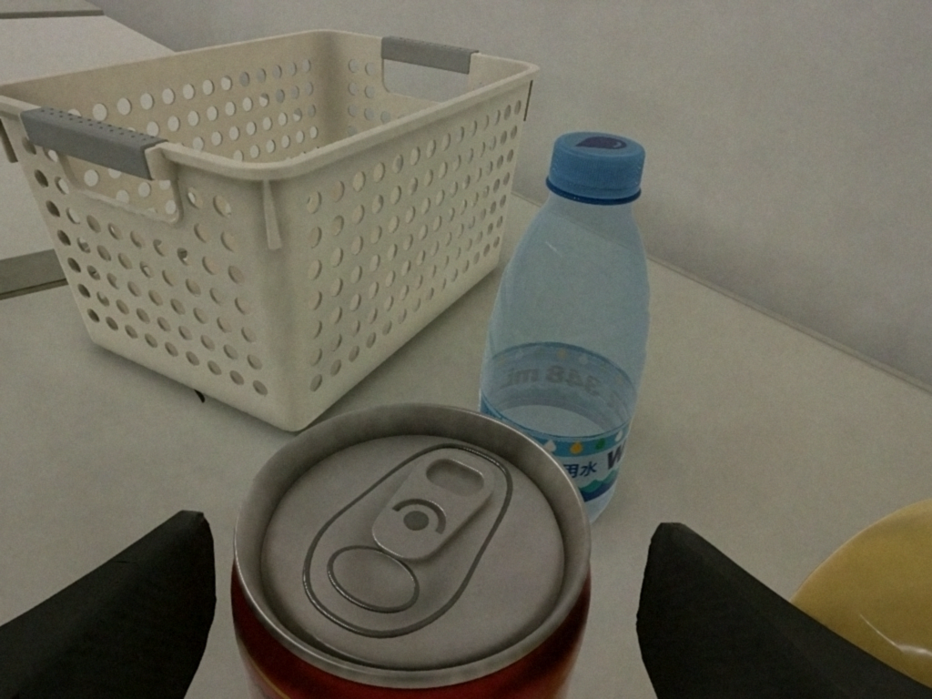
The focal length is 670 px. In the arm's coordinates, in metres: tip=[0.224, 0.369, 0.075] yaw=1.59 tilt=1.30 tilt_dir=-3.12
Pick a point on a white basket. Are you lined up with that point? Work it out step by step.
White basket: pixel (305, 312)
Spot straight below the gripper: below the picture
Error right in the picture: about -0.063 m
Error up in the picture: about 0.181 m
Picture right, in the arm's axes = (cos(yaw), sin(yaw)) = (cos(1.59), sin(1.59)) = (-0.019, 1.000)
Picture up, in the arm's axes = (-sin(yaw), cos(yaw)) = (-1.000, -0.019)
Move = error right * picture right + error up * picture up = -0.063 * (-0.019, 1.000) + 0.181 * (-1.000, -0.019) = (-0.180, -0.066) m
Goal = tip + move = (0.224, 0.369) + (-0.180, -0.066) = (0.044, 0.303) m
Length of the move = sqrt((-0.180)^2 + (-0.066)^2) = 0.192 m
Lined up (within 0.02 m)? 0.192 >= 0.02, so no
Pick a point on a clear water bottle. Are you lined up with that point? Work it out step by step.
Clear water bottle: pixel (572, 314)
Spot straight below the gripper: below the picture
Error right in the picture: about 0.043 m
Error up in the picture: about 0.124 m
Picture right, in the arm's axes = (cos(yaw), sin(yaw)) = (cos(1.59), sin(1.59)) = (-0.019, 1.000)
Picture up, in the arm's axes = (-sin(yaw), cos(yaw)) = (-1.000, -0.019)
Move = error right * picture right + error up * picture up = 0.043 * (-0.019, 1.000) + 0.124 * (-1.000, -0.019) = (-0.125, 0.041) m
Goal = tip + move = (0.224, 0.369) + (-0.125, 0.041) = (0.099, 0.410) m
Length of the move = sqrt((-0.125)^2 + 0.041^2) = 0.132 m
Lined up (within 0.02 m)? 0.132 >= 0.02, so no
